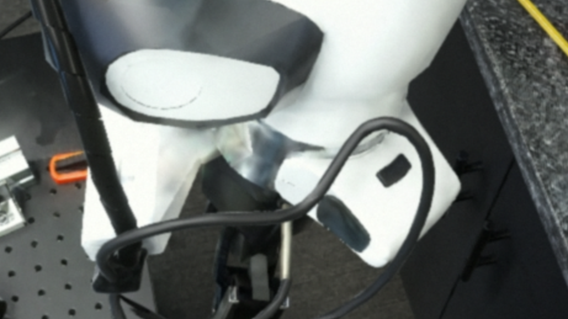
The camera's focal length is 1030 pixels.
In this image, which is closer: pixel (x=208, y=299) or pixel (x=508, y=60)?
Pixel (x=508, y=60)

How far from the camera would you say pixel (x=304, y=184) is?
About 487 mm

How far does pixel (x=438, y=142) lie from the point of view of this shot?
About 1269 mm

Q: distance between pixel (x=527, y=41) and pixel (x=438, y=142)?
About 305 mm

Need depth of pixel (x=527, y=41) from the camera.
About 981 mm

